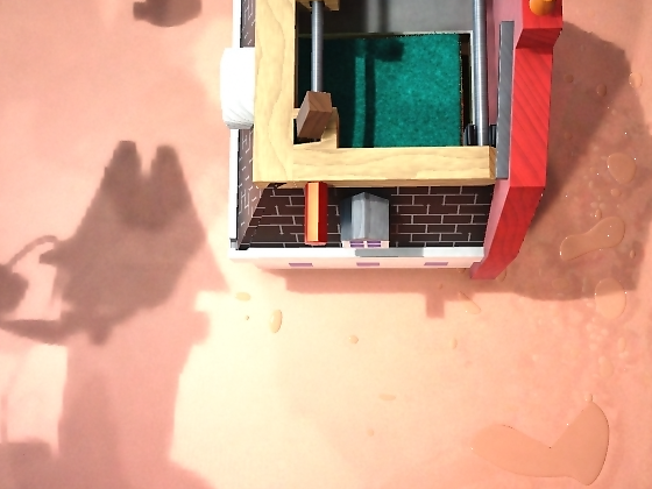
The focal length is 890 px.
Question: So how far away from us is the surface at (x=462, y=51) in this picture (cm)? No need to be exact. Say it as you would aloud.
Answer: forty-seven centimetres

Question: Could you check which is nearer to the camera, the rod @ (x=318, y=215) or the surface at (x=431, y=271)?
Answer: the rod @ (x=318, y=215)

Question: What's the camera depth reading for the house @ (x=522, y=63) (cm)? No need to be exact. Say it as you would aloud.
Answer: thirty-three centimetres

